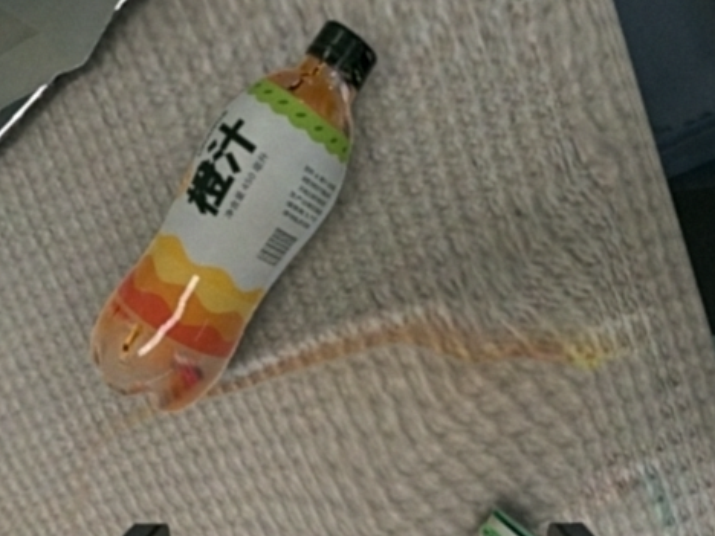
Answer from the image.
Comparing the orange drink bottle located at 226,264 with the point at 194,83, the nearer to the camera is the orange drink bottle located at 226,264.
The point at 45,219 appears at a camera distance of 0.373 meters.
The point at 378,345 sits 0.368 meters from the camera.
The point at 6,257 sits 0.375 meters from the camera.
The distance of the point at 167,353 from the orange drink bottle located at 226,264 is about 0.052 meters.
